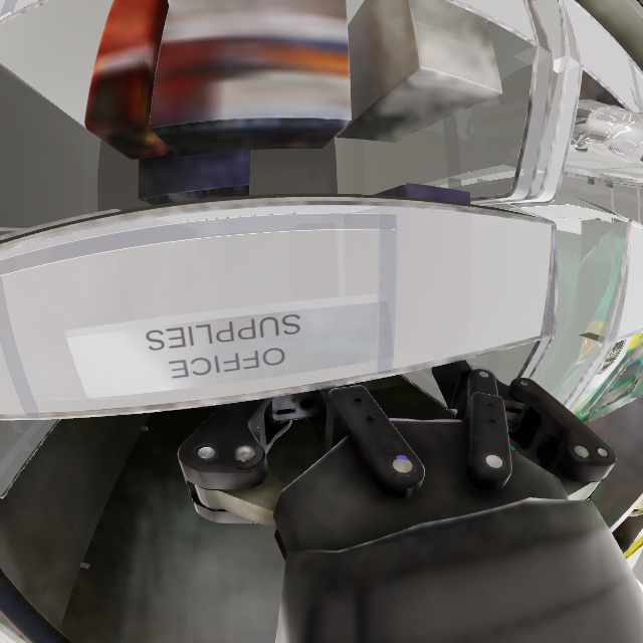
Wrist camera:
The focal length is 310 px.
The picture puts the surface at <401, 440> at a depth of eight centimetres.
By my estimate, the surface at <293, 126> is ten centimetres from the camera.
Measured point to point, the surface at <235, 44> and the surface at <431, 2> are eight centimetres apart.
Comparing how far the surface at <333, 34> and the surface at <247, 147> are from the camera, the nearer is the surface at <333, 34>.
Seen from the camera, the surface at <431, 2> lies at a depth of seven centimetres.
Measured in 3D, the distance from the surface at <293, 126> to the surface at <247, 147> is three centimetres.
